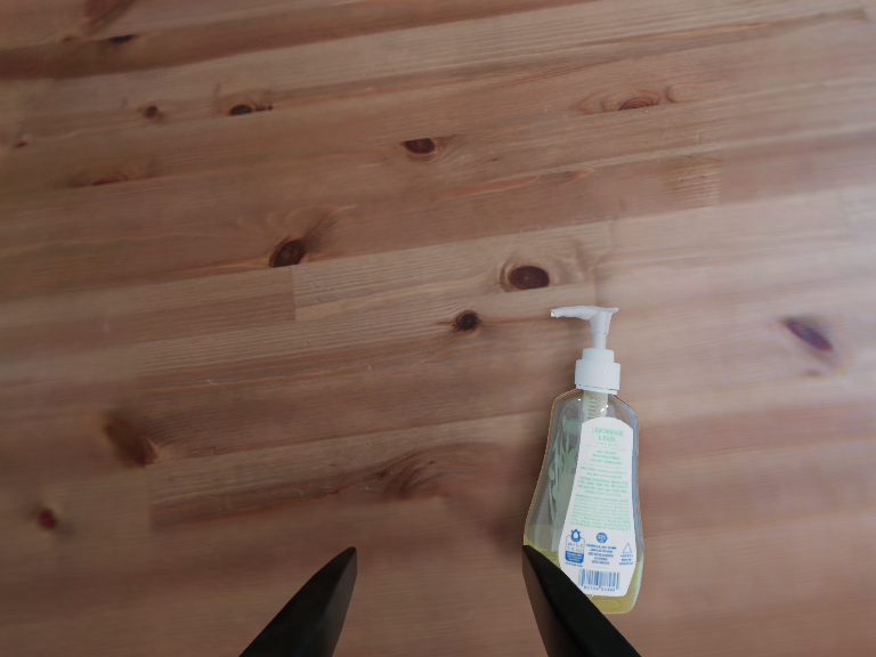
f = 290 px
Q1. My fingers vs the clear bottle at column 603, row 538: how far apart, left to right?
A1. 9.9 cm to the right

Q2. With respect to the gripper, is the surface at column 61, row 527 located on the left or on the right?
A2. left

Q3. Distance the end effector must still advance to come level with the clear bottle at column 603, row 538?
A3. 5.2 cm

Q4. In the wrist cam, what up/down offset separates the end effector's pointing axis from the surface at column 364, row 132?
A4. 27.4 cm up

Q5. How should I move — left/right, up/down — so the gripper aims at the surface at column 372, row 213?
A5. 5.4 cm to the left; 20.2 cm up

Q6. Compute the distance along the gripper's forward axis from the finger tips to the surface at column 364, row 132.
A6. 11.0 cm

